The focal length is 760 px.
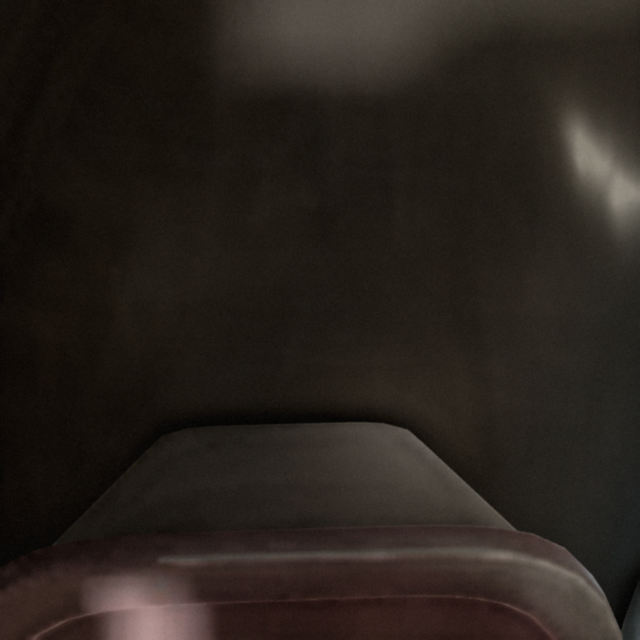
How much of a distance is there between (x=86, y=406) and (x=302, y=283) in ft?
0.14

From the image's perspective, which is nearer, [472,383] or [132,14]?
[132,14]

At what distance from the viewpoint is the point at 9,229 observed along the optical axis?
0.388ft

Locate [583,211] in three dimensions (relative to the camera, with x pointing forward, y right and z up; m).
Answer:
(0.123, 0.043, 0.018)

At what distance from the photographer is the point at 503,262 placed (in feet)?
0.41

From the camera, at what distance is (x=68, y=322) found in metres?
0.12

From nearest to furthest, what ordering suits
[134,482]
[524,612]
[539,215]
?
[524,612] → [134,482] → [539,215]

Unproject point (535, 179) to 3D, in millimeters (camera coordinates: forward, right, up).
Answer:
(121, 34, 22)

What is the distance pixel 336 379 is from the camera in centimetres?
12.9

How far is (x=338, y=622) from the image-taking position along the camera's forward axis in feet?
0.25

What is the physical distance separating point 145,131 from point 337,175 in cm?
3.0

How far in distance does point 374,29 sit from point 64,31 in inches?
1.78

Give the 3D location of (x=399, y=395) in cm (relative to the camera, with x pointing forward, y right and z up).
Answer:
(13.1, 1.4, -1.3)

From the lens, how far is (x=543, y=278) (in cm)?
12.6

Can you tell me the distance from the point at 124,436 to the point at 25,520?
0.02 m

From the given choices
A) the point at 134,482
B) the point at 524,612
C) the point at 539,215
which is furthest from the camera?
the point at 539,215

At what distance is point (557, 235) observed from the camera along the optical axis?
124mm

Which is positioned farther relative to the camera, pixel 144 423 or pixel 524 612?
pixel 144 423

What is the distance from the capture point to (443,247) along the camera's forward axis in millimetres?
123

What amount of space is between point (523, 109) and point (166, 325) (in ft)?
0.22

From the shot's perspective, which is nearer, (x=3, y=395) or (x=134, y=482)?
(x=134, y=482)

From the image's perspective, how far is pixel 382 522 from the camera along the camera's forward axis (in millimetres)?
84

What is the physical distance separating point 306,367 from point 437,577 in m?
0.06
